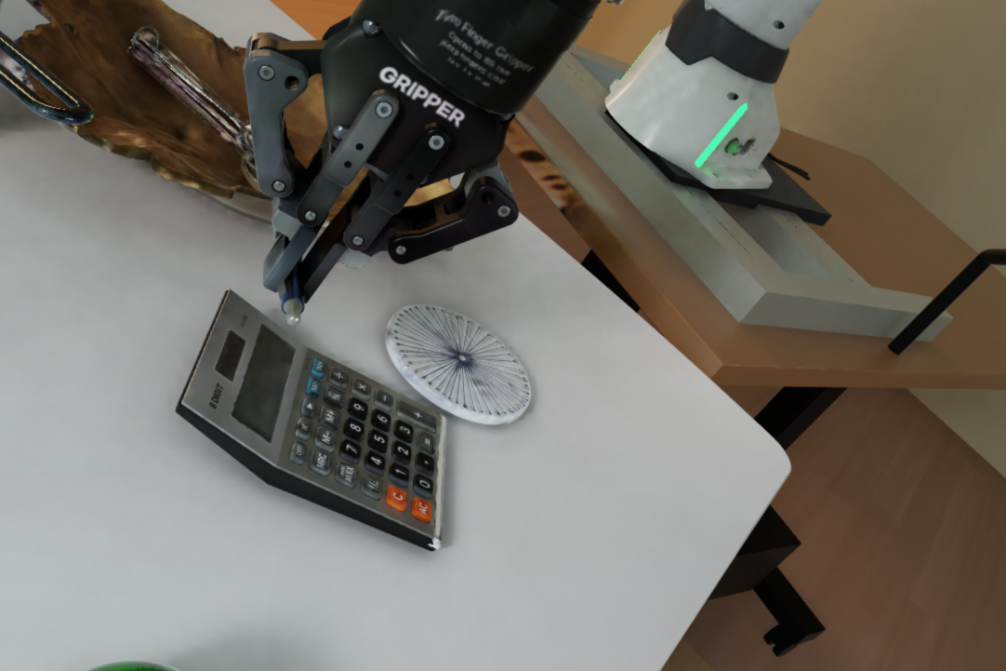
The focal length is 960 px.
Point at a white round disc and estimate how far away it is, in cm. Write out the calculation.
Pixel: (495, 382)
Edge pixels: (390, 319), (525, 409)
Size in the image = sqrt((525 - 390)^2 + (409 - 319)^2) = 162 px
Real size ≈ 10.1 cm
Depth = focal length * real size / size in the image = 960 * 10.1 / 162 = 59.9 cm
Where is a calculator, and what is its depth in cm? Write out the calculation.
Pixel: (231, 387)
Edge pixels: (197, 356), (443, 501)
Size in the image = sqrt((443 - 197)^2 + (501 - 356)^2) = 286 px
Real size ≈ 14.3 cm
Depth = focal length * real size / size in the image = 960 * 14.3 / 286 = 48.0 cm
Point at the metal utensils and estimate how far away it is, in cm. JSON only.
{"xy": [169, 60], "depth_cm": 65.1}
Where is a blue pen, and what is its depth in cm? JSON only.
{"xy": [288, 288], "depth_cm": 41.9}
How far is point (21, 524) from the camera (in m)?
0.374
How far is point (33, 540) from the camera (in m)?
0.372
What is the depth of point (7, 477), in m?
0.387
